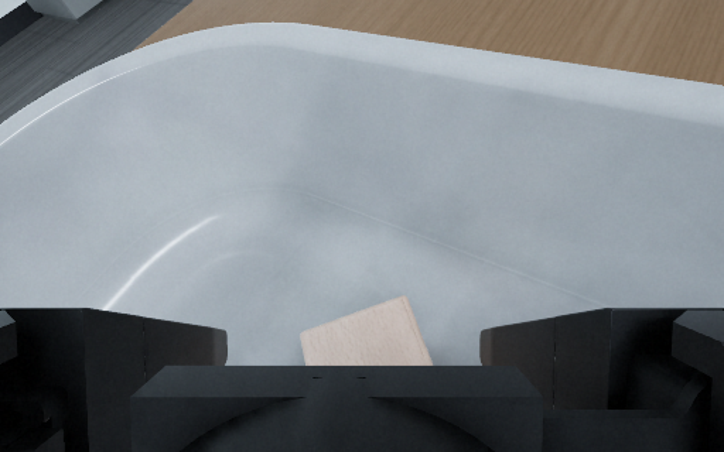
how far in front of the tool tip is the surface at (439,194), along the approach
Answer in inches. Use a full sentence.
The forward offset of the surface at (439,194) from the gripper's fingertips along the gripper's pointing direction is 2.1 in.
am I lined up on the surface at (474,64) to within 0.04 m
No.
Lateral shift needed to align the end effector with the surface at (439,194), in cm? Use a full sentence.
To be in line with the surface at (439,194), the fingertips should slide 3.7 cm right.
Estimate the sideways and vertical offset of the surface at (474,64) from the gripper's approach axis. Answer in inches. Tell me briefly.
The gripper should go 1.7 in right and 3.8 in up.
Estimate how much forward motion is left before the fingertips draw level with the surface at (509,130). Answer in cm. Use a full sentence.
The approach-axis offset between the TCP and the surface at (509,130) is 1.7 cm.
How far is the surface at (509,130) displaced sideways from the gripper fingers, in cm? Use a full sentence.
Lining my fingers up with the surface at (509,130) takes a sideways move of 5.7 cm right.
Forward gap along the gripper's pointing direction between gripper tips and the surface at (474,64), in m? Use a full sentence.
In the gripper's forward direction, the gap from the tips to the surface at (474,64) measures 0.017 m.
